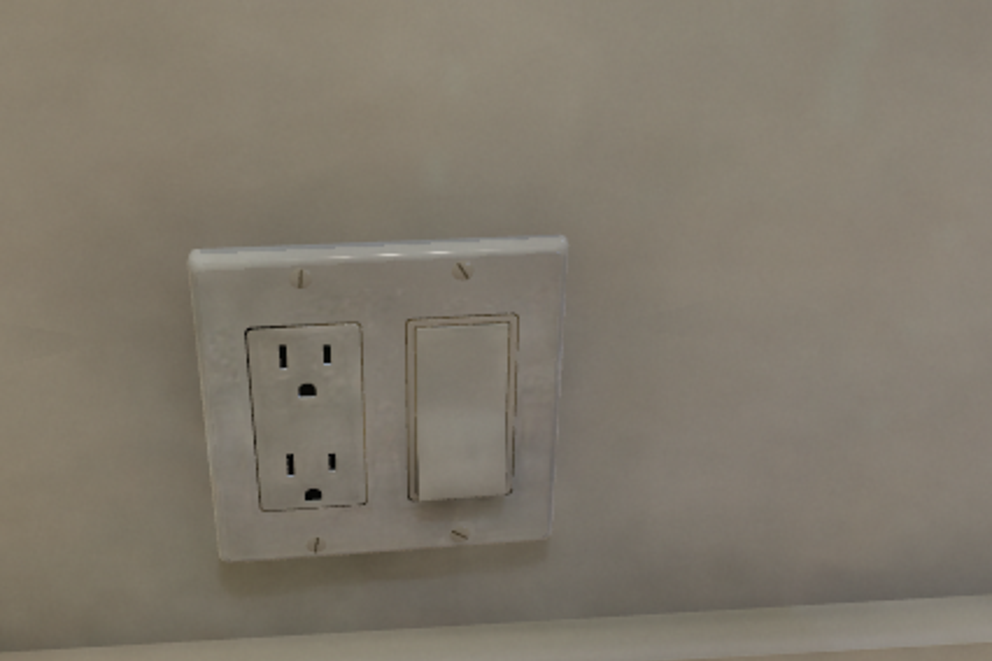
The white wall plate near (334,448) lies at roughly thirty-four centimetres from the camera.
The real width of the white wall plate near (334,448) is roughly eleven centimetres.
